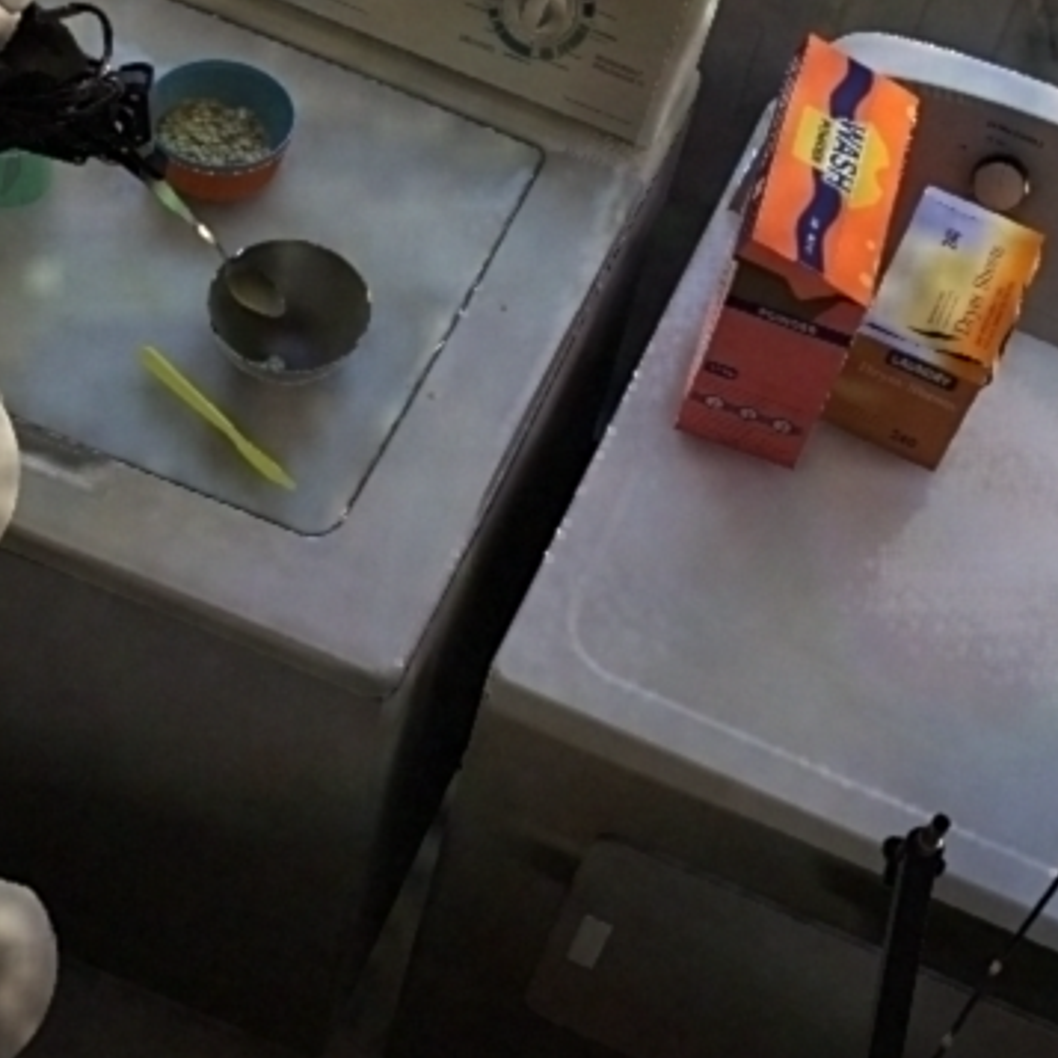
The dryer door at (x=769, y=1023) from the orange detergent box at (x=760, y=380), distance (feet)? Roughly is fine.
2

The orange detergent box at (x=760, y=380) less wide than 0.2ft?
Nope.

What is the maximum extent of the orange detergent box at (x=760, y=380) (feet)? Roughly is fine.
1

